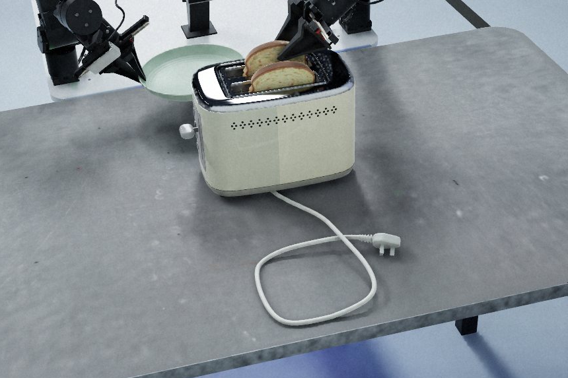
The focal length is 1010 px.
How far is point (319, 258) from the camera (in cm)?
150.1
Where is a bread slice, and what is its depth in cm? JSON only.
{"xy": [261, 78], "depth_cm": 154.7}
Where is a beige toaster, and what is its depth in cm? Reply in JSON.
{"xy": [264, 142], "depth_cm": 157.1}
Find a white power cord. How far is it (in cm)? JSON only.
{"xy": [376, 242], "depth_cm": 148.4}
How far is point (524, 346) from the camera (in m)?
2.37
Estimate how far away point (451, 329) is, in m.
2.43
